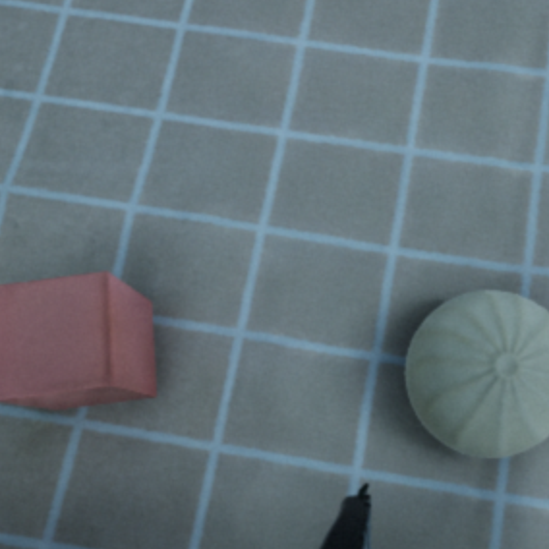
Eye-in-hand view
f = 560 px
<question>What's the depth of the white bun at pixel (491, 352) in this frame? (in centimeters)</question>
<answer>approximately 14.0 centimeters</answer>
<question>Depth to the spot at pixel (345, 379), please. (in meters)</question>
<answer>approximately 0.184 meters</answer>
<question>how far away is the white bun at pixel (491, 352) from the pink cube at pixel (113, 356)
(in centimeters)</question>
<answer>approximately 10.6 centimeters</answer>
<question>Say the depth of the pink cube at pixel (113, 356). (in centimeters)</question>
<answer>approximately 16.6 centimeters</answer>
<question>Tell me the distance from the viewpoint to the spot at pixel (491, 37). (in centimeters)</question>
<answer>approximately 21.5 centimeters</answer>
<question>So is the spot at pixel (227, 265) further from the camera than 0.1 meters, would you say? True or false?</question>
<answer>true</answer>
